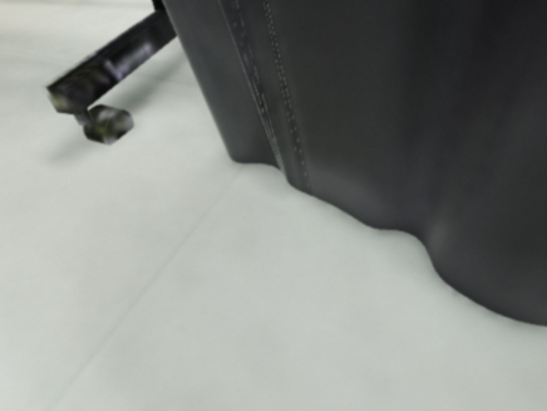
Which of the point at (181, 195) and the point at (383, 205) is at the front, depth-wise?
point at (383, 205)
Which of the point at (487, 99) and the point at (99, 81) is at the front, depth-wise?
point at (487, 99)
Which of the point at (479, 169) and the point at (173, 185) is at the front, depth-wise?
point at (479, 169)
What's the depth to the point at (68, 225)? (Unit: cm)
32.9
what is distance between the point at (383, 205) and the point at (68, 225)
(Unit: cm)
27.2
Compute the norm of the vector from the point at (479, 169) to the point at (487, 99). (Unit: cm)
3.4
